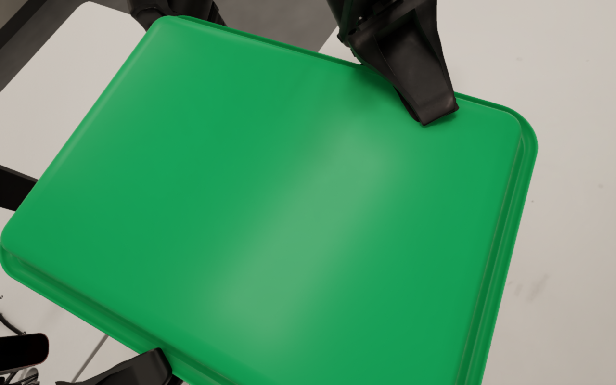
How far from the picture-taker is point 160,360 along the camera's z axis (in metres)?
0.184

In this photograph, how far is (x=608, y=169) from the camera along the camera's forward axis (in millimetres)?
316

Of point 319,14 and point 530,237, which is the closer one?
point 530,237

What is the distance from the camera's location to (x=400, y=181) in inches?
7.54

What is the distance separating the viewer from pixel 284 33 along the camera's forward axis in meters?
1.639

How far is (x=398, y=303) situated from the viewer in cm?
16.9

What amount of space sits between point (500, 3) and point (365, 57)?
0.370 metres

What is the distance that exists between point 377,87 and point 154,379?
0.228 meters

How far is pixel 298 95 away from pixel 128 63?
13.9 centimetres

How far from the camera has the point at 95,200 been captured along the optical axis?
207mm

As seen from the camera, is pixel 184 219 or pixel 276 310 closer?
pixel 276 310

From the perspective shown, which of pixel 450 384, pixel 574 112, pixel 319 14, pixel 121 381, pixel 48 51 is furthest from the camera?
pixel 319 14

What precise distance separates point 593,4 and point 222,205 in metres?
0.509

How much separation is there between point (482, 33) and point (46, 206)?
507 millimetres

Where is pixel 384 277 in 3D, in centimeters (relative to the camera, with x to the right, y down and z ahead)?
(4.3, 4.7, 17.4)

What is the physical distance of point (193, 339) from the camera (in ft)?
0.568

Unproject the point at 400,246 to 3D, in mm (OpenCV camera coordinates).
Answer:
(53, 31, 179)

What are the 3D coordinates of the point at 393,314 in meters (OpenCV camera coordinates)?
(0.046, 0.065, 0.168)

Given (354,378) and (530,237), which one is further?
(530,237)

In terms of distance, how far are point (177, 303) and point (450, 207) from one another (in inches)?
6.59

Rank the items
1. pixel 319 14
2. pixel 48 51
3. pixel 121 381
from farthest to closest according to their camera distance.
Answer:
pixel 319 14, pixel 48 51, pixel 121 381

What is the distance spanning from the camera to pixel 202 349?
0.171 metres

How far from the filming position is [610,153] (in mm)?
321
